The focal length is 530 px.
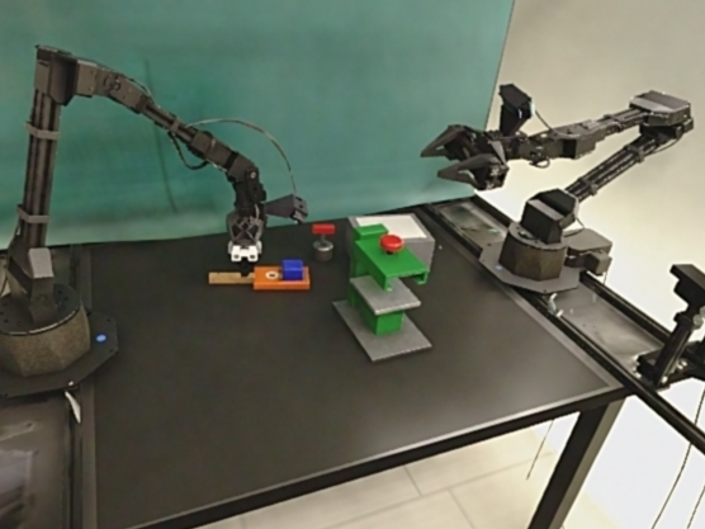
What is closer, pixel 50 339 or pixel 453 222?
pixel 50 339

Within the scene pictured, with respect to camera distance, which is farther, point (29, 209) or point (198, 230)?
point (198, 230)

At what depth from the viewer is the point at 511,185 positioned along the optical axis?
1.714m

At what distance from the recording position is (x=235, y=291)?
1.044m

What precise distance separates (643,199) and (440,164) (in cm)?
49.4

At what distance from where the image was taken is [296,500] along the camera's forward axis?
1474 mm

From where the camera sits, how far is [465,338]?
984 mm

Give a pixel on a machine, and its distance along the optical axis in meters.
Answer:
(372, 246), 0.922 meters

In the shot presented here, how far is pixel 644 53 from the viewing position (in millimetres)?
1241

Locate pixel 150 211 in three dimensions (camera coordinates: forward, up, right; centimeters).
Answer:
(116.0, 11.9, -45.1)

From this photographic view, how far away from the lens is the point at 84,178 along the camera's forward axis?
1.081 metres

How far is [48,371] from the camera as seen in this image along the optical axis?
757 mm

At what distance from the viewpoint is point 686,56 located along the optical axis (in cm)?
115.6

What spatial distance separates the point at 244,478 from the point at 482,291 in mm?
644

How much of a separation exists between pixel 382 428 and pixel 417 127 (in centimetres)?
82.2

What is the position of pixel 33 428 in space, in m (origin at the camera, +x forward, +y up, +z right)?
(0.724, -0.230, -0.448)

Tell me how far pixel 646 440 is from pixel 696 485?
0.142 m

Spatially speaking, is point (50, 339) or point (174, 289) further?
point (174, 289)
